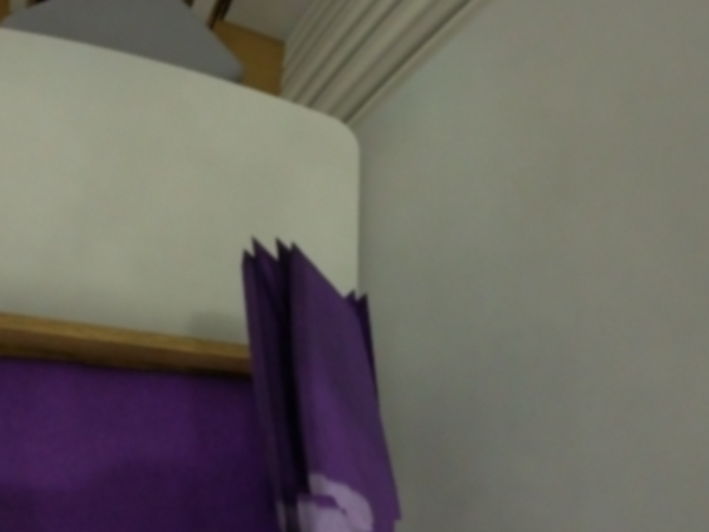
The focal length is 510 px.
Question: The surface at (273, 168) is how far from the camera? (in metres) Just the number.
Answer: 0.384

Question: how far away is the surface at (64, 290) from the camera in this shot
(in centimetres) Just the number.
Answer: 27.2

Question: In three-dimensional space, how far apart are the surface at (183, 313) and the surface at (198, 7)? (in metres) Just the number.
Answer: 1.132

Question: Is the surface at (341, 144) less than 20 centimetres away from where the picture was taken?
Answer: No.

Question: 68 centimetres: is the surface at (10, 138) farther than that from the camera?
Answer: No.

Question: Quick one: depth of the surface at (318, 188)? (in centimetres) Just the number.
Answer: 40.0

